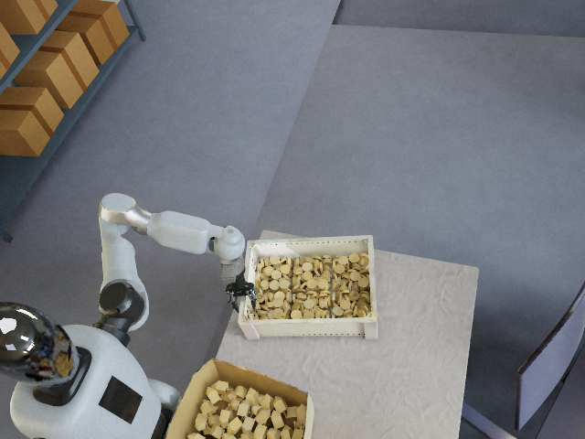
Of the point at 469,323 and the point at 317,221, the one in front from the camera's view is the point at 469,323.
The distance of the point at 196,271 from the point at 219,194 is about 54 cm.
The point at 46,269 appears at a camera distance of 312 cm.
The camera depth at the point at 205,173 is 338 cm.
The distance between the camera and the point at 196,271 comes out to 296 cm.
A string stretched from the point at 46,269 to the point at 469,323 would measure 244 cm.
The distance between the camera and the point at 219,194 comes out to 326 cm.
